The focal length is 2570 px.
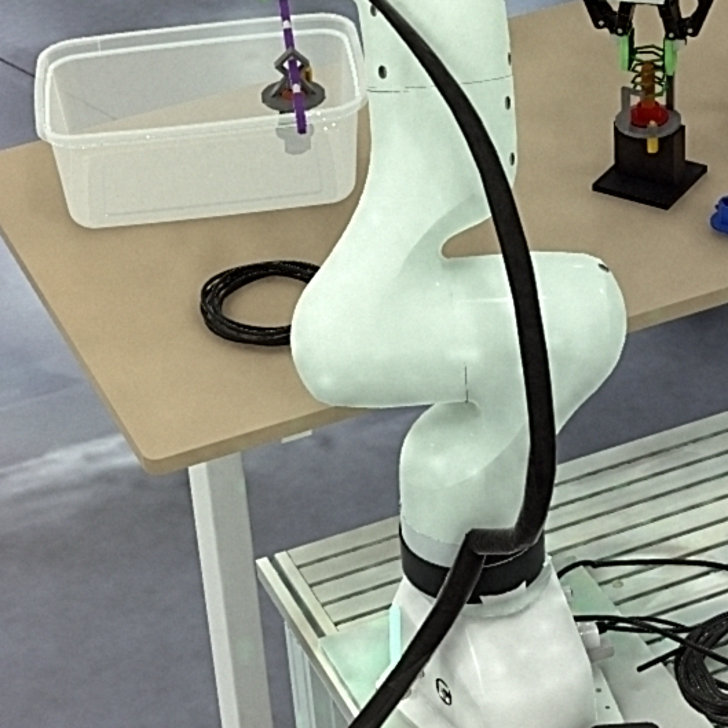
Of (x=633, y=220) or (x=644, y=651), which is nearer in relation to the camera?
(x=644, y=651)

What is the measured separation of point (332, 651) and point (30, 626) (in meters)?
1.309

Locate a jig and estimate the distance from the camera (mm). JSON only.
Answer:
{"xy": [664, 172], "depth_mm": 2520}

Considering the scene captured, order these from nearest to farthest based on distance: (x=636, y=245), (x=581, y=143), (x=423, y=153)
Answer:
(x=423, y=153), (x=636, y=245), (x=581, y=143)

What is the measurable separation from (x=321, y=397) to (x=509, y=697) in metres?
0.288

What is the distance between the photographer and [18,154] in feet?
8.806

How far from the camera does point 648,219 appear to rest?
2495 millimetres

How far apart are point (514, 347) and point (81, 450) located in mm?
1887

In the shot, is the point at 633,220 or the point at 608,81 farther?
the point at 608,81

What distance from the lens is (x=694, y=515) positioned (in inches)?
91.57

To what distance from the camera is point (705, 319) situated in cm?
389.2

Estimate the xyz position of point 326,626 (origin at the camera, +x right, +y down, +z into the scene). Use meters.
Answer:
(-0.032, 0.228, 2.234)

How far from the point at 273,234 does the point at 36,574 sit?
3.729 feet

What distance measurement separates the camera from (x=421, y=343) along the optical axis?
6.332 ft

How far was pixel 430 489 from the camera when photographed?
6.603 feet

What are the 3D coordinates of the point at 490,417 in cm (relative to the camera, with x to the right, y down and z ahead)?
(9.7, 4.1, 198.2)

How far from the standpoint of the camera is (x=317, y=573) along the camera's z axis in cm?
229.6

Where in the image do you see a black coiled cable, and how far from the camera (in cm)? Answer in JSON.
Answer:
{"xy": [245, 273], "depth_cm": 244.7}

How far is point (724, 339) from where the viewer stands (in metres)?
3.847
